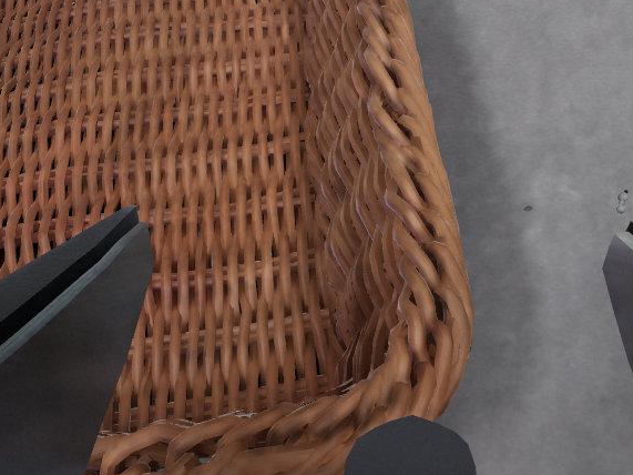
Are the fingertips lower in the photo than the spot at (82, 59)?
yep

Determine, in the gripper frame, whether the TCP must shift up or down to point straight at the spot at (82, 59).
down

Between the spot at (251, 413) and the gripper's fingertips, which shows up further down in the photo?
the spot at (251, 413)

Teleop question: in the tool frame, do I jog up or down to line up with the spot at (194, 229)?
down

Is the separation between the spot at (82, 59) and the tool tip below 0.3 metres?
yep

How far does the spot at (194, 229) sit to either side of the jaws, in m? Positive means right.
-0.058

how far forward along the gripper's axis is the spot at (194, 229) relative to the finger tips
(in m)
0.099

